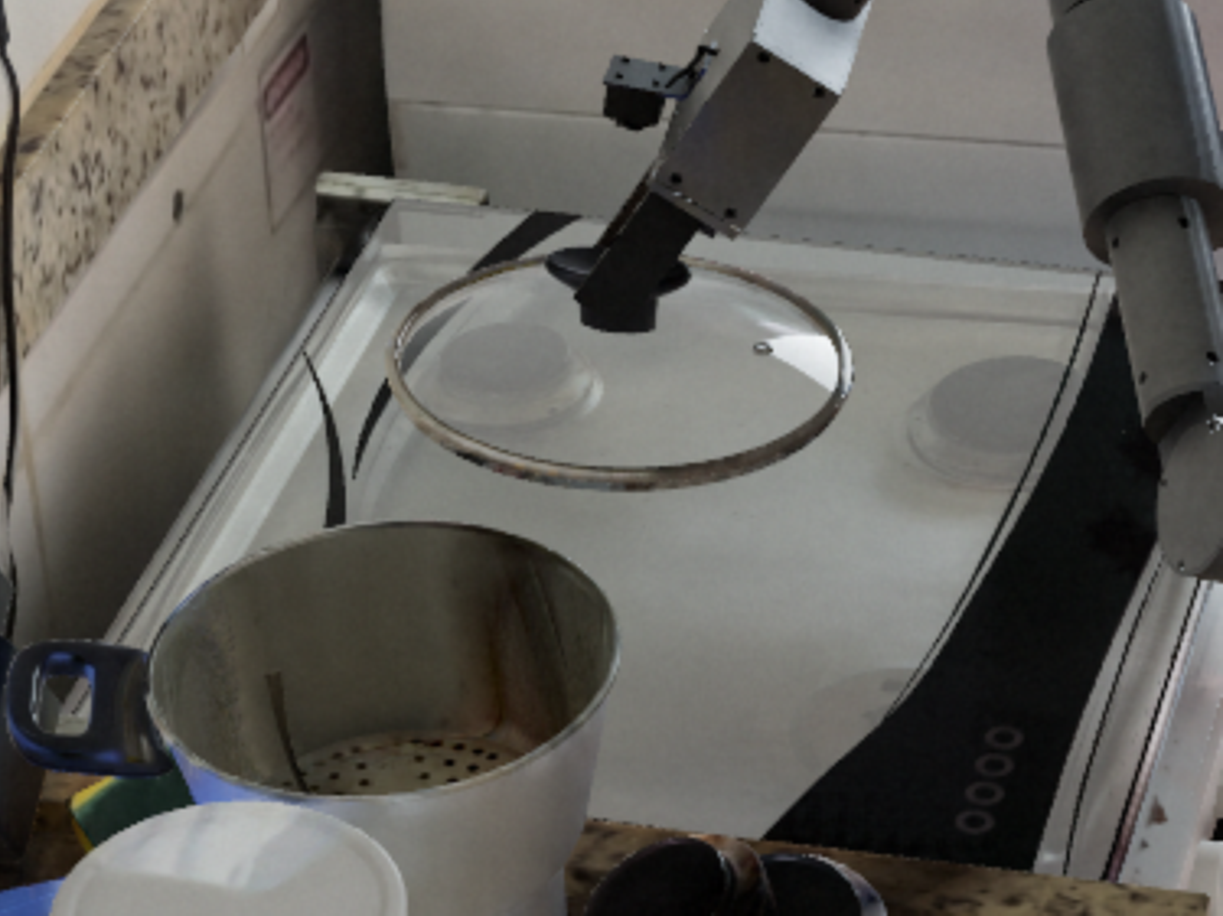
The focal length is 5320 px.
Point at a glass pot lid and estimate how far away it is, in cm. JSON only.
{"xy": [471, 373], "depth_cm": 229.5}
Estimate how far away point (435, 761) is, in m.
2.100
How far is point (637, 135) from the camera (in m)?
2.886
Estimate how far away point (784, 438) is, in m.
2.253
